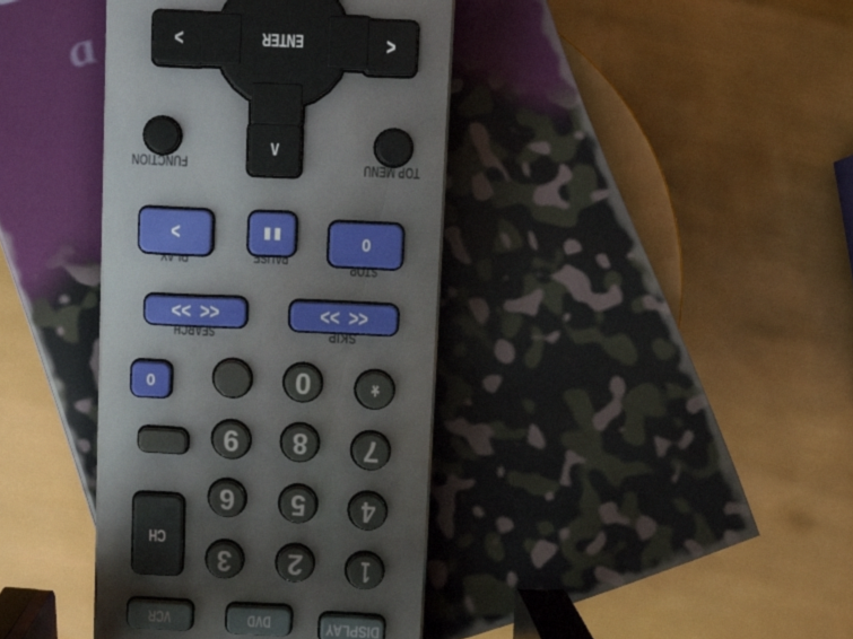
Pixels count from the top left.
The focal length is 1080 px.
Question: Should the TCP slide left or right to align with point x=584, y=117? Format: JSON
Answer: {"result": "right"}

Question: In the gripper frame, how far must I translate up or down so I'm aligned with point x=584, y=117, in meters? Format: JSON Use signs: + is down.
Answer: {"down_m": -0.079}

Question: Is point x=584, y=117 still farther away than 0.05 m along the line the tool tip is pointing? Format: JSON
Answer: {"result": false}

